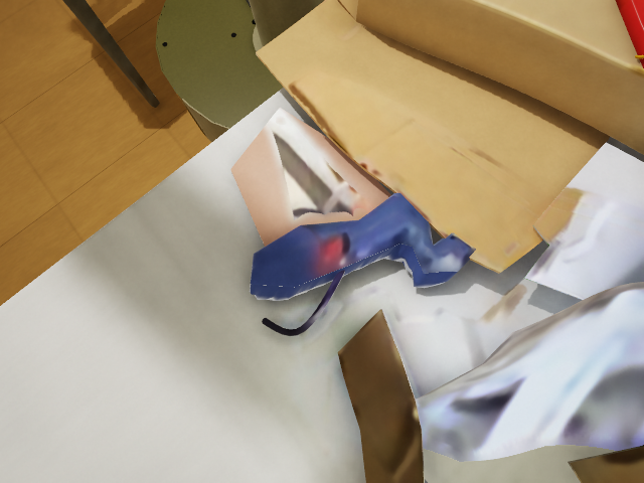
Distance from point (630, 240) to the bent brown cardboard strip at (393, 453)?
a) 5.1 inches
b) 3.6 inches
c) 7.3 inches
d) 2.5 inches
c
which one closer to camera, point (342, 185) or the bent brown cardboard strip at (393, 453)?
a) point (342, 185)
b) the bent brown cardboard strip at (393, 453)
b
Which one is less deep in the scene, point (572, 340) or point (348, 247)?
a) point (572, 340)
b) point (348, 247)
a
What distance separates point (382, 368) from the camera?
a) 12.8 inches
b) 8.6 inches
b
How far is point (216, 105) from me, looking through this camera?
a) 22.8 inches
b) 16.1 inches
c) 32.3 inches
c
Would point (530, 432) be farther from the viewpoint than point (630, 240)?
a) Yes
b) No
b
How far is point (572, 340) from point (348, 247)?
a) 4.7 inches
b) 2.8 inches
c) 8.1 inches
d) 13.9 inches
a
